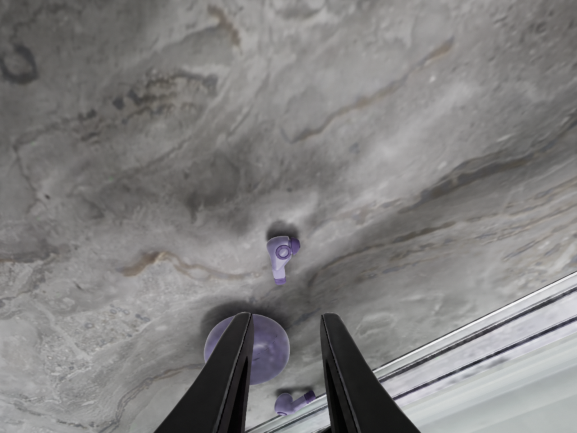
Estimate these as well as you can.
depth of the spot at 6,346 - 159mm.
the spot at 467,82 camera range - 98mm.
viewer distance to the spot at 495,163 - 114mm.
